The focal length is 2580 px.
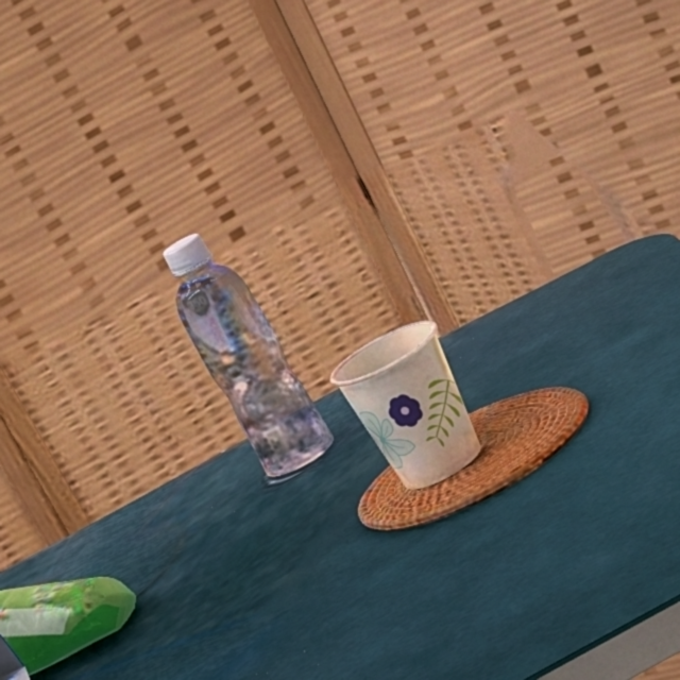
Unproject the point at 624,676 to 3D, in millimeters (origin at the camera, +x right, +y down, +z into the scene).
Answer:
(137, 163, 1249)

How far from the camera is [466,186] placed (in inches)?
85.64

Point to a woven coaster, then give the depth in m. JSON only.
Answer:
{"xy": [502, 428], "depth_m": 1.589}

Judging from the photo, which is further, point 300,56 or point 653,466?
point 300,56

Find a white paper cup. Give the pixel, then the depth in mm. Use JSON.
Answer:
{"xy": [420, 426], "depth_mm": 1542}

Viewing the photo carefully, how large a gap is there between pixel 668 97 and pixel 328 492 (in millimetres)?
545

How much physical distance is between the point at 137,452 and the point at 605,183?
460mm

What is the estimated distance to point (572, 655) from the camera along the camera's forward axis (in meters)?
1.241

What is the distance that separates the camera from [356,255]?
2231 millimetres

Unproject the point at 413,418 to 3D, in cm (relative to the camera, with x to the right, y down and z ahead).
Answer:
(4.4, 4.7, 154.0)

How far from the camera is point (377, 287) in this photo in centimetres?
224.0

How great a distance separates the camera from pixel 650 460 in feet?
4.681

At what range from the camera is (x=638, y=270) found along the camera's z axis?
5.847 ft

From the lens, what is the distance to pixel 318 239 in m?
2.221

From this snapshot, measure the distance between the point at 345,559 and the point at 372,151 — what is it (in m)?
0.727

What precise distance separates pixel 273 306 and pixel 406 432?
2.256 ft

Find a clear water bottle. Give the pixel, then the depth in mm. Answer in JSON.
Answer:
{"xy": [225, 340], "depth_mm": 1727}

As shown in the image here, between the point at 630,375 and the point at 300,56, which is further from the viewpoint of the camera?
the point at 300,56

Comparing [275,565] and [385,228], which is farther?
[385,228]

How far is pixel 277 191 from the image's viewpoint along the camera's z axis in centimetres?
220.7
